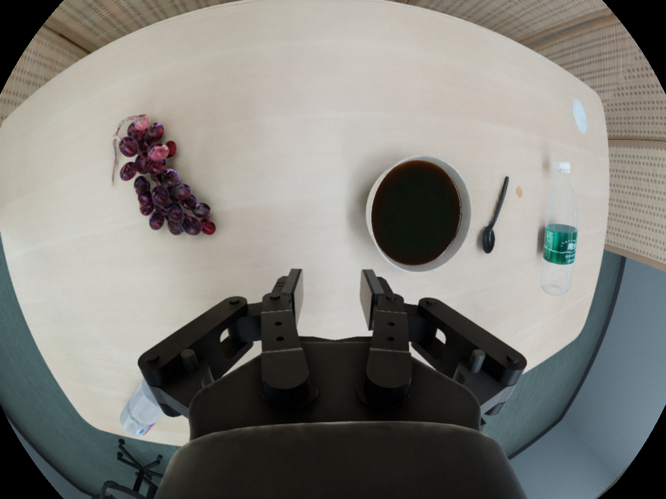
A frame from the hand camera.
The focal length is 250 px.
farther object (the spot at (279, 93) | the black spoon at (486, 242)): the black spoon at (486, 242)
which nearer the spot at (490, 242) or the spot at (356, 347): the spot at (356, 347)
Euclidean distance the clear bottle at (559, 258) to the black spoon at (486, 242): 15.5 centimeters
the clear bottle at (559, 258) z distance from camera: 29.7 centimeters
distance from the spot at (92, 97) to the spot at (279, 93): 26.5 centimeters
